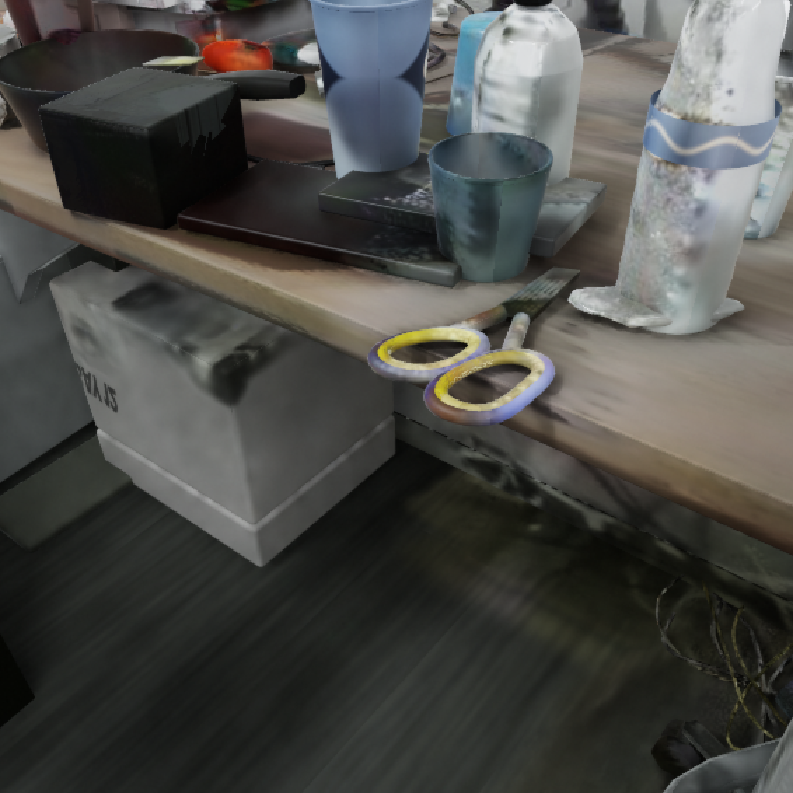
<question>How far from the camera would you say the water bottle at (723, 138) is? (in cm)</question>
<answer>40.6 cm.</answer>
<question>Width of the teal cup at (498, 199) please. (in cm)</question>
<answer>6.5 cm.</answer>
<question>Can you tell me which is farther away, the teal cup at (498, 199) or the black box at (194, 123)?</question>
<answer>The black box.</answer>
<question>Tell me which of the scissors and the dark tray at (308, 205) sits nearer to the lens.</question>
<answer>The scissors.</answer>
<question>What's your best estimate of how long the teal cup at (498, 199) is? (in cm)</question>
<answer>9.7 cm.</answer>
